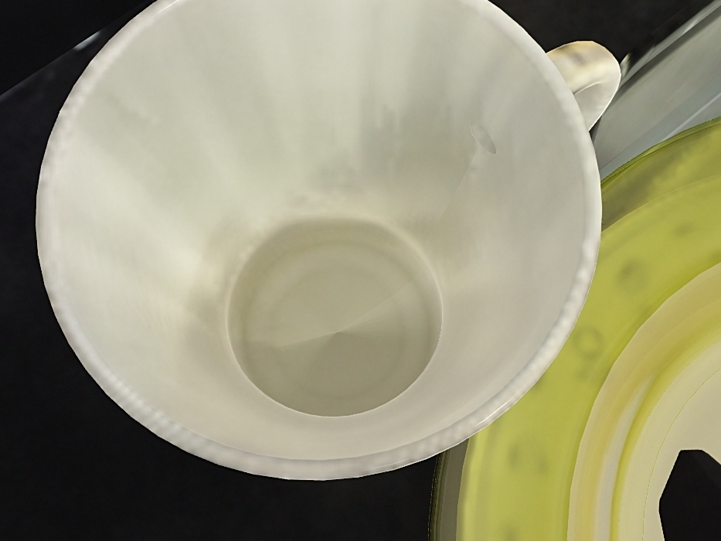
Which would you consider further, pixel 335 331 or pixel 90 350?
pixel 335 331

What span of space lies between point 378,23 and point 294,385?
0.386 feet

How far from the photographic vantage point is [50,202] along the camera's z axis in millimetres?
127

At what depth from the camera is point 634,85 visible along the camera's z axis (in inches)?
11.90

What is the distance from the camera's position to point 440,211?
0.193m

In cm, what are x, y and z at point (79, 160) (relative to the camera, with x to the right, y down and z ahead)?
(-4.9, -1.9, 13.6)

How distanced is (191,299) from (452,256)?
65 mm

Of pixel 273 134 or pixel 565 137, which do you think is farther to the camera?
pixel 273 134

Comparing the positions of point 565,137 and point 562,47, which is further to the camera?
point 562,47

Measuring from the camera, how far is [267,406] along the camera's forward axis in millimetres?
183

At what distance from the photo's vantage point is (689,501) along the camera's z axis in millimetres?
106

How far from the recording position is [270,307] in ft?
0.782

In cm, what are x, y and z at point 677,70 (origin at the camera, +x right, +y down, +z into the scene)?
(13.5, -8.5, 33.1)

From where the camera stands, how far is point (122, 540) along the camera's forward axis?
0.726 feet

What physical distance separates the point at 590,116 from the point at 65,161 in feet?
0.383

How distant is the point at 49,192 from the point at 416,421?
0.242 feet

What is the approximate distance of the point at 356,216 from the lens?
0.225m
